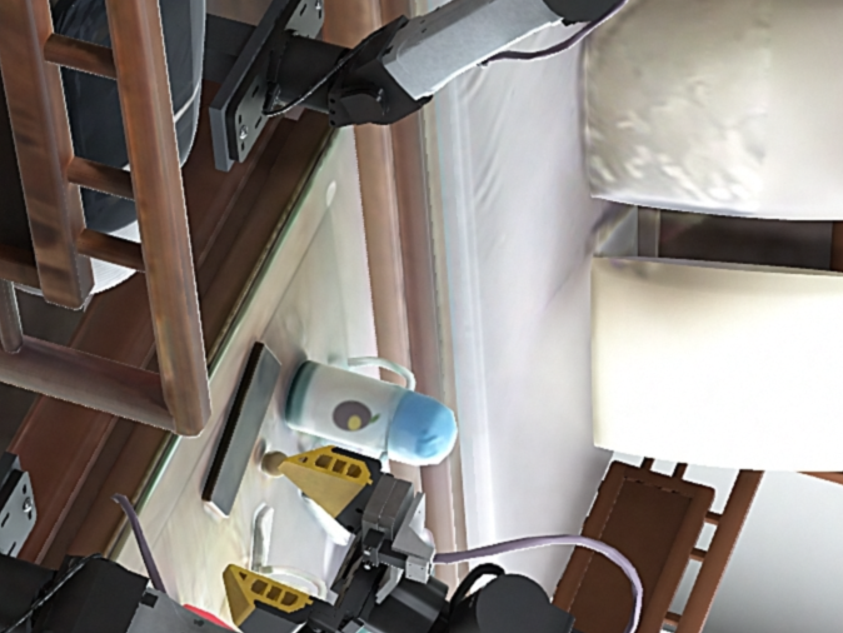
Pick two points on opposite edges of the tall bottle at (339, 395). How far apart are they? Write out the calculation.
Physical size ≈ 10.8 cm
Opposite edges: (294, 378), (393, 416)
Apparent size = √((393 − 294)² + (416 − 378)²) = 106 px
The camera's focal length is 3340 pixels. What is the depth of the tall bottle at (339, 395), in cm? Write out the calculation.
Distance = focal length × physical size ÷ apparent size = 3340 × 10.8 ÷ 106 = 340.3 cm
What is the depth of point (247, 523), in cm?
324.4
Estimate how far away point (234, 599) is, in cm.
231.6
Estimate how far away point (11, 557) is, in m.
2.65
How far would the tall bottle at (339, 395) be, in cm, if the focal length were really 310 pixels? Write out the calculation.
Distance = focal length × physical size ÷ apparent size = 310 × 10.8 ÷ 106 = 31.6 cm
